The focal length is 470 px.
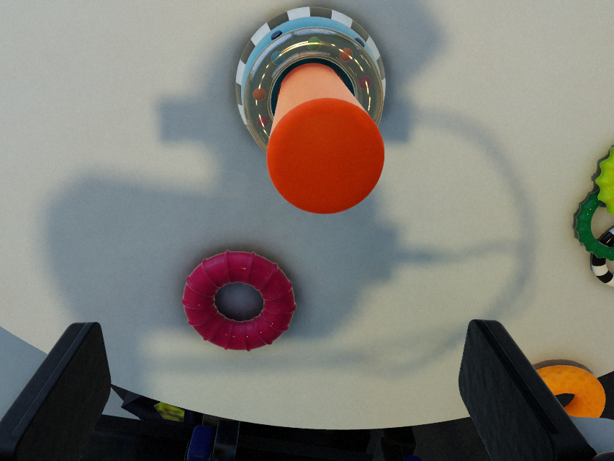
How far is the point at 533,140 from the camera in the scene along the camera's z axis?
35.3 cm

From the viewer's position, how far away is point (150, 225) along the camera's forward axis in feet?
1.226

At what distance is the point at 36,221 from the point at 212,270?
151mm

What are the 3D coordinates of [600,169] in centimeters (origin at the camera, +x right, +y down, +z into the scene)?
(22.2, -4.6, 36.4)

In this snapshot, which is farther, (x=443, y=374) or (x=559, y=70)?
(x=443, y=374)

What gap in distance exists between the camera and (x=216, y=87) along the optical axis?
0.332 metres

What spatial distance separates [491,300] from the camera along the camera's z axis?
1.343 feet

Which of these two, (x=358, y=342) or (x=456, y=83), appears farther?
(x=358, y=342)

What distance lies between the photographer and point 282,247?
384 mm

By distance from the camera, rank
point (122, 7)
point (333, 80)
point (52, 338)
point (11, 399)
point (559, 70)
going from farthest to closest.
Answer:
point (11, 399) > point (52, 338) > point (559, 70) > point (122, 7) > point (333, 80)

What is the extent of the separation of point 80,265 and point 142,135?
0.130 metres

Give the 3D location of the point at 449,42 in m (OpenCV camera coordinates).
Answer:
(0.097, -0.129, 0.324)

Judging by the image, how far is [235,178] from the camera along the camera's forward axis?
0.360 metres

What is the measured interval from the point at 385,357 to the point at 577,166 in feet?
0.732

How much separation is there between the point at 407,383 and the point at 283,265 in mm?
172

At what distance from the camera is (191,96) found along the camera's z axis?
0.333 meters

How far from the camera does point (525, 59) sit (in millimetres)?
330
